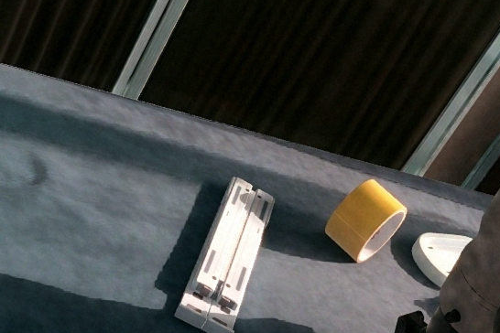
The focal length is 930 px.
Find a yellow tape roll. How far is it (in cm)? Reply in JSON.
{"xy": [375, 208], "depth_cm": 110.3}
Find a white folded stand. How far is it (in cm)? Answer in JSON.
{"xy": [217, 283], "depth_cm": 95.2}
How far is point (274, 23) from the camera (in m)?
1.365
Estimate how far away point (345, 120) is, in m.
1.479
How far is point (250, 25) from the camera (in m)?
1.361
